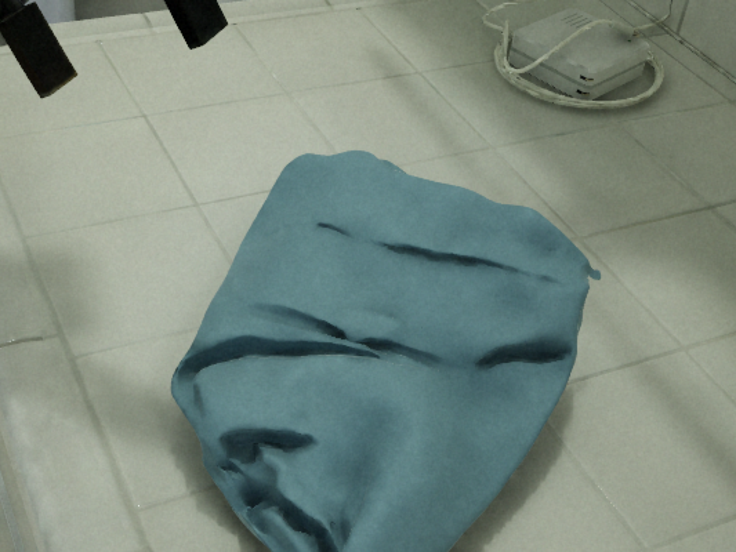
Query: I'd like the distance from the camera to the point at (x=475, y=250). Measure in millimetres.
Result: About 584 mm
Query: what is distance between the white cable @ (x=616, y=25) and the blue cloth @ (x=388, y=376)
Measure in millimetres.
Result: About 478 mm
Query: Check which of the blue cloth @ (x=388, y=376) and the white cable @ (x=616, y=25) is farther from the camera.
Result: The white cable
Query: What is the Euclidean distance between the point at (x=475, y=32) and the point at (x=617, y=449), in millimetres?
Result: About 461 mm
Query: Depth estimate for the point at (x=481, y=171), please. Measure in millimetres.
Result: About 809 mm
